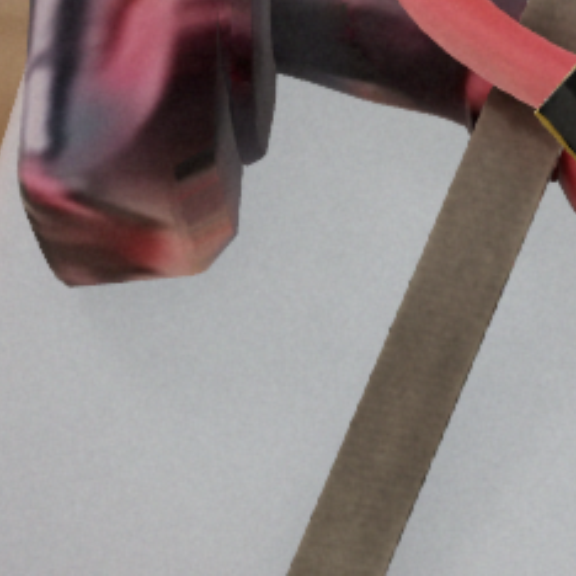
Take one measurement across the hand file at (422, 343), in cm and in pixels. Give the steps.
True span ≈ 2.7 cm
Edge pixels: (389, 329), (472, 364)
Apparent span = sqrt((472 - 389)^2 + (364 - 329)^2) = 90 px
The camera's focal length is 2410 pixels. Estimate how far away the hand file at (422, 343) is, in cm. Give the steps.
Depth = focal length * true span / apparent span = 2410 * 2.7 / 90 = 72.3 cm
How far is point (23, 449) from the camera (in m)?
0.721
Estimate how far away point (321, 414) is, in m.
0.726
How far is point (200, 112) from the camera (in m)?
0.677
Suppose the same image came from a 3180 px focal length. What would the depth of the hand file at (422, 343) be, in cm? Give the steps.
Depth = focal length * true span / apparent span = 3180 * 2.7 / 90 = 95.4 cm
